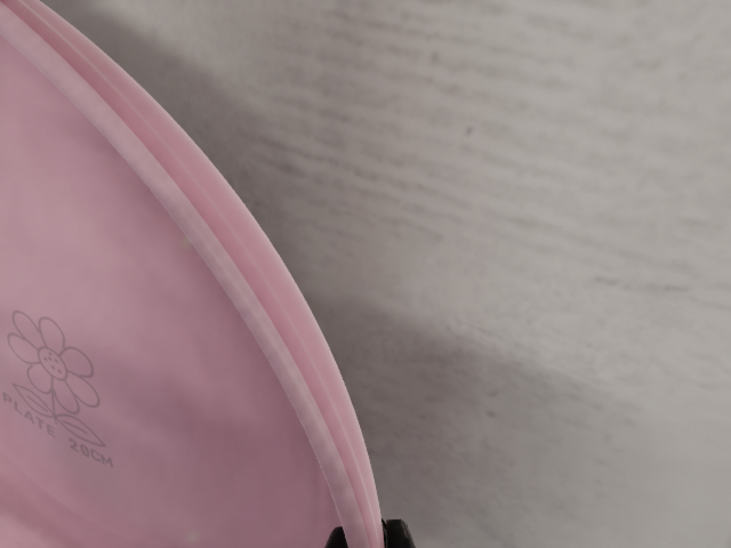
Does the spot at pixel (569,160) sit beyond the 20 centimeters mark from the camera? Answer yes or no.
No
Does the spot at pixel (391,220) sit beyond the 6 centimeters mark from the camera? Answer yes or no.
Yes
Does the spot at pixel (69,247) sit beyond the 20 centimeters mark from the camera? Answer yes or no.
No
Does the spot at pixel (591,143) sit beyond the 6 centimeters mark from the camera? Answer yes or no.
Yes
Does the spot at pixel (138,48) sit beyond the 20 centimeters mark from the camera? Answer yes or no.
No
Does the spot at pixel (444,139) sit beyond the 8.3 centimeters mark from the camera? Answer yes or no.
Yes
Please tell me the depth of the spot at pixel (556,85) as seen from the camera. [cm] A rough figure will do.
9 centimeters
